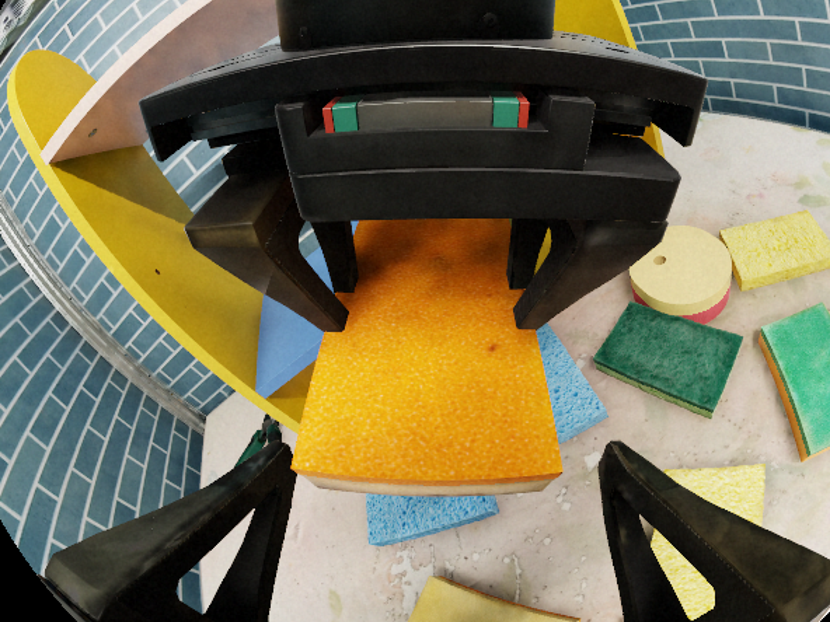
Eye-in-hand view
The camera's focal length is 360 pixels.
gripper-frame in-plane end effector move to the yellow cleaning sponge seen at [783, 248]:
right 0.324 metres; up 0.016 metres
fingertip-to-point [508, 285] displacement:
right 0.021 metres; up 0.034 metres; forward 0.050 metres
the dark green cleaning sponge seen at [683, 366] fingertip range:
0.232 metres
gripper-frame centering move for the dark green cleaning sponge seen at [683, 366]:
right 0.183 metres; down 0.070 metres
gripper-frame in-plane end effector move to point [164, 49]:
left 0.197 metres; up 0.169 metres
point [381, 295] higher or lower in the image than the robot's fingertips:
higher
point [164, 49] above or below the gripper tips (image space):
above
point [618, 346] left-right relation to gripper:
right
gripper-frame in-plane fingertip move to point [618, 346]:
right 0.144 metres; down 0.077 metres
